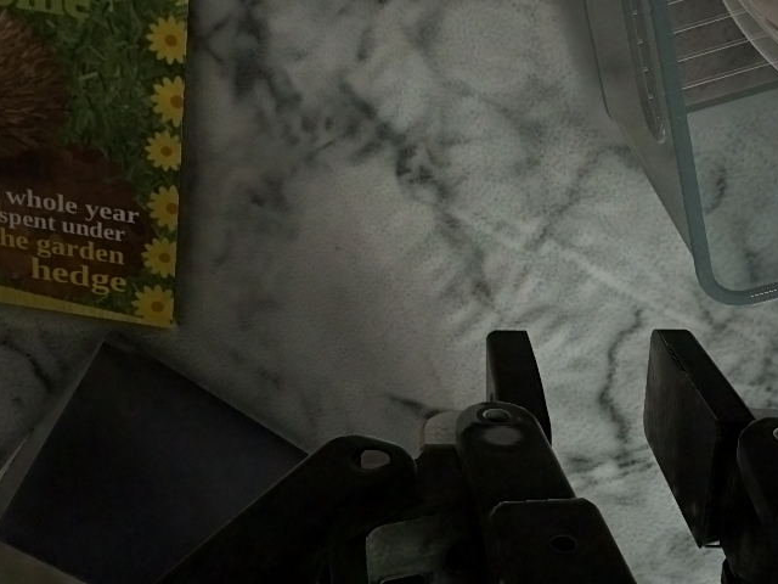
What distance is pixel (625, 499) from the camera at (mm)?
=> 395
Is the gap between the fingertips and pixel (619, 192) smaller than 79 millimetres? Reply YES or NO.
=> NO
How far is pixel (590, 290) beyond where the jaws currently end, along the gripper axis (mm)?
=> 176
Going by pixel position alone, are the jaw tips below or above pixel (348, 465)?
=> above
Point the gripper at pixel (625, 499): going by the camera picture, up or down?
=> down
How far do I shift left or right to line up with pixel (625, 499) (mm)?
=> 62 right
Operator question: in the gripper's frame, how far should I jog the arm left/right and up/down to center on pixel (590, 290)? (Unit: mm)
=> 36 right, 48 down
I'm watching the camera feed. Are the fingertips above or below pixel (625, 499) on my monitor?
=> above
